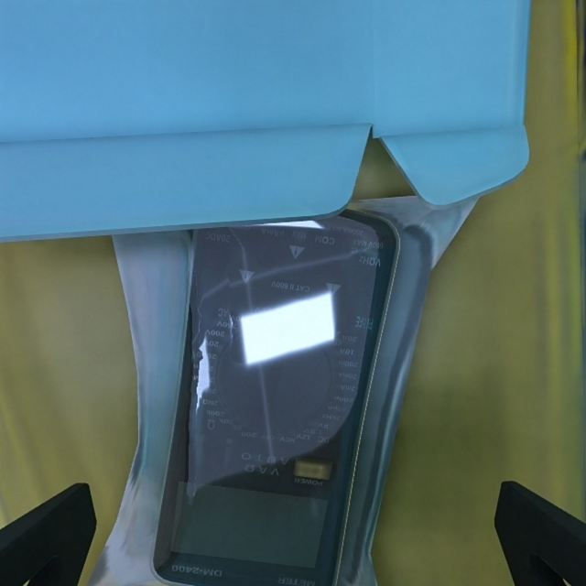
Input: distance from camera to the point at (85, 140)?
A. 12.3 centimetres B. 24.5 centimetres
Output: A. 12.3 centimetres
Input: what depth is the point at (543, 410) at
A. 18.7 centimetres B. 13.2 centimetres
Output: A. 18.7 centimetres
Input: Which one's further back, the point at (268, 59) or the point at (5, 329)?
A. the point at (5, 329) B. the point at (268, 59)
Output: A. the point at (5, 329)
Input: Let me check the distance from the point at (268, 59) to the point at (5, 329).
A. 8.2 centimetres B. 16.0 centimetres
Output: B. 16.0 centimetres
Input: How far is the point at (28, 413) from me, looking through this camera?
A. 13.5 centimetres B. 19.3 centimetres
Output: B. 19.3 centimetres
